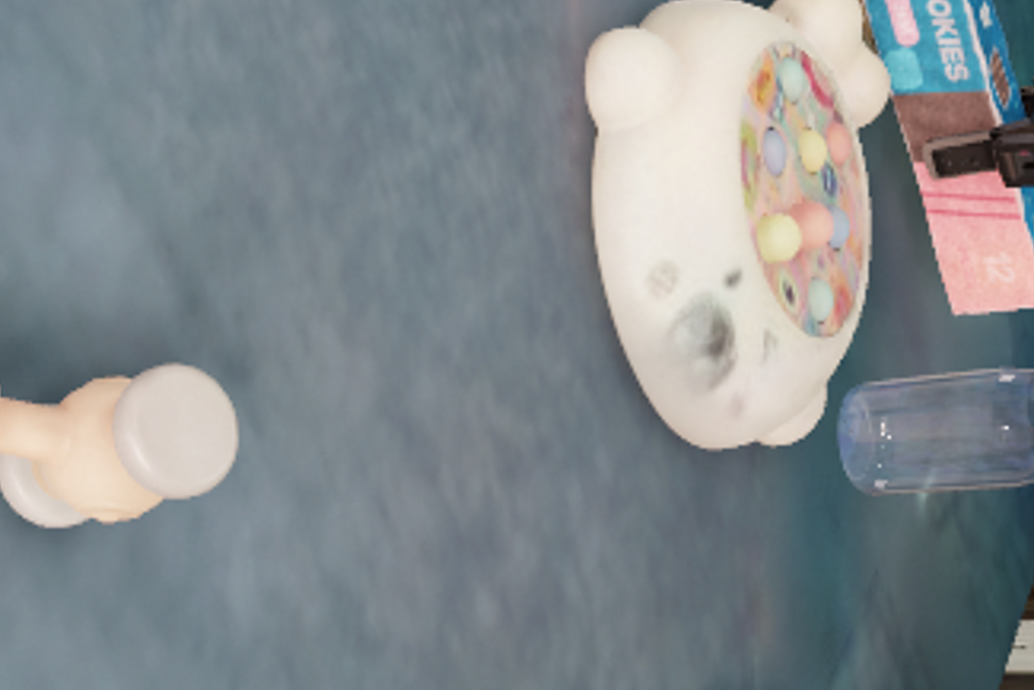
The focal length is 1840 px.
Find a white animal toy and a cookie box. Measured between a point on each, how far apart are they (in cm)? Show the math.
White animal toy: pixel (685, 205), depth: about 78.9 cm
Cookie box: pixel (1010, 236), depth: about 98.7 cm
Difference in the image plane: about 18.9 cm
Depth difference = 98.7 - 78.9 = 19.8 cm
Total distance = sqrt(difference in the image plane^2 + depth difference^2) = sqrt(18.9^2 + 19.8^2) = 27.4 cm
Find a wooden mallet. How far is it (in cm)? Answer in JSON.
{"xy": [84, 446], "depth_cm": 47.1}
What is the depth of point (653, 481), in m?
0.819
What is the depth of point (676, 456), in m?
0.839
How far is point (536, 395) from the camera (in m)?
0.743
